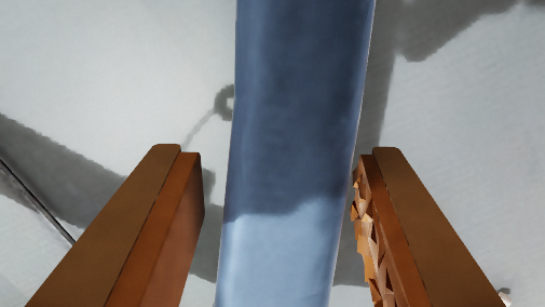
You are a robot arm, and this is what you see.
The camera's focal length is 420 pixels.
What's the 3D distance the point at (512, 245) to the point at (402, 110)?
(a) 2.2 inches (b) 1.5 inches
a
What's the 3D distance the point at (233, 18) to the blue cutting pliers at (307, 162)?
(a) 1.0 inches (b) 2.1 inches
b
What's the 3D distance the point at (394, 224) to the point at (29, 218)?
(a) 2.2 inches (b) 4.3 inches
b
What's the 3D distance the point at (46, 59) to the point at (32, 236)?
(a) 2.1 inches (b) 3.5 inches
a
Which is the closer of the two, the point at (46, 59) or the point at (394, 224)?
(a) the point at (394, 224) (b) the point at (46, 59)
a
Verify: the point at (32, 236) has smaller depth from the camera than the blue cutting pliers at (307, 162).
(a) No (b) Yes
a
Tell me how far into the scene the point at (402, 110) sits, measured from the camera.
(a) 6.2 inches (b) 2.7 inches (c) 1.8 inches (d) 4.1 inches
d
